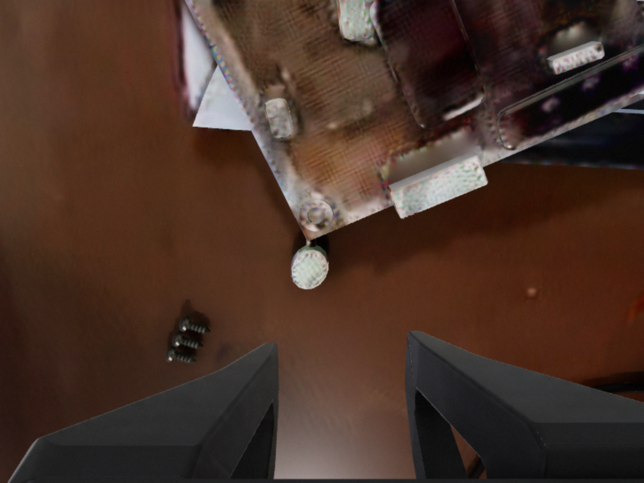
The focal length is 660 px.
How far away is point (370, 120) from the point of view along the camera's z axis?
0.158 metres

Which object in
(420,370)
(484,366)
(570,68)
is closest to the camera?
(484,366)

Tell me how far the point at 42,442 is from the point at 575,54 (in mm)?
133

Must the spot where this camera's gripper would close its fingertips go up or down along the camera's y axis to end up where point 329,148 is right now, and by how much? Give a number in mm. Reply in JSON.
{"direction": "up", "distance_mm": 50}

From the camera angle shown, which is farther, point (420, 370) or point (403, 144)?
point (403, 144)

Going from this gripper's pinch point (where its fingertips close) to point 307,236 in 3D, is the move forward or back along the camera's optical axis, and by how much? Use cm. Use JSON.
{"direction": "forward", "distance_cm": 2.3}

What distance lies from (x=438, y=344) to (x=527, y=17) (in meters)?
0.080

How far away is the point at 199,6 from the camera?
0.149 m

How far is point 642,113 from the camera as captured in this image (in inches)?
6.42

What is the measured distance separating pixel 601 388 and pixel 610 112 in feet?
0.329

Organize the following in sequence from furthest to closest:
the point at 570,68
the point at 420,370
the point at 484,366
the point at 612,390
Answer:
the point at 612,390 > the point at 570,68 > the point at 420,370 > the point at 484,366

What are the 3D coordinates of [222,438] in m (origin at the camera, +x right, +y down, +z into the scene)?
(-0.012, 0.024, 0.081)

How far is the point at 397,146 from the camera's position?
161 millimetres

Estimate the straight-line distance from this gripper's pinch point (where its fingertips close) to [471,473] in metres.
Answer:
0.108

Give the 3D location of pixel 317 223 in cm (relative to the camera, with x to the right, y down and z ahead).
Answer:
(-0.1, -0.5, 16.7)

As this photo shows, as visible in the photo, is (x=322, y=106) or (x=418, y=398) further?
(x=322, y=106)

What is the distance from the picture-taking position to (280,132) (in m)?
0.156

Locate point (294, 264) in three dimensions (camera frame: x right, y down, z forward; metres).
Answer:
(-0.008, 0.007, 0.195)

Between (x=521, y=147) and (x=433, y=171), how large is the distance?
0.022 m

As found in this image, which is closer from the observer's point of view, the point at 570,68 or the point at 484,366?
the point at 484,366

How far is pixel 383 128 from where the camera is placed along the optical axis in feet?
0.522

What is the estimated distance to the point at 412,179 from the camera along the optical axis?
0.522 feet

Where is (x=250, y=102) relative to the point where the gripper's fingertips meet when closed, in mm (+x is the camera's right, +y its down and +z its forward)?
(-21, -60, 11)

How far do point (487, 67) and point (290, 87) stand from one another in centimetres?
4.6

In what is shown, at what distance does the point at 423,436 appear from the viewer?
0.416 ft

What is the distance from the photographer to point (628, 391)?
215mm

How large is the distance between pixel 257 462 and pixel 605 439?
0.249ft
